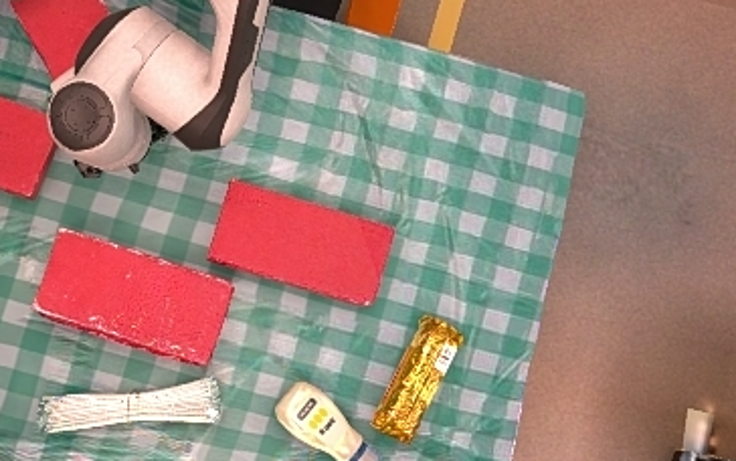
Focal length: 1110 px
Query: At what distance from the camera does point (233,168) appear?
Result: 1.5m
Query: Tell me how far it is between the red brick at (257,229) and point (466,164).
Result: 0.3m
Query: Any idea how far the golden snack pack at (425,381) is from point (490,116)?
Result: 0.4m
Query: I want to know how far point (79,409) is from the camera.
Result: 1.4m
